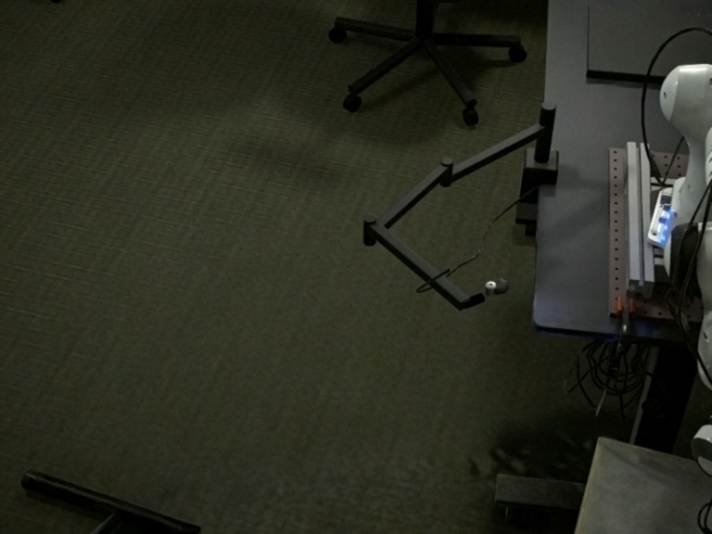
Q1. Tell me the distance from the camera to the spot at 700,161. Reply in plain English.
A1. The depth is 2.11 m.

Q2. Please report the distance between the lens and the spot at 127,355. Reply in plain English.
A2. Looks like 3.16 m.

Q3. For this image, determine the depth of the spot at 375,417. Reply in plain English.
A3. I'd estimate 3.02 m.

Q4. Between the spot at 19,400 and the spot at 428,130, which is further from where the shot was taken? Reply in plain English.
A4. It's the spot at 428,130.

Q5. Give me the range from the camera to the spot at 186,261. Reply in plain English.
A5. I'd say 3.39 m.

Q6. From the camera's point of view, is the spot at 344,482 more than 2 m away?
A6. yes

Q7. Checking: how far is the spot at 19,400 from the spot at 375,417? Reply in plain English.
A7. Straight line: 0.87 m.

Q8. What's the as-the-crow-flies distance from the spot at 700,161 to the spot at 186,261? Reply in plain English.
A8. Roughly 1.66 m in a straight line.

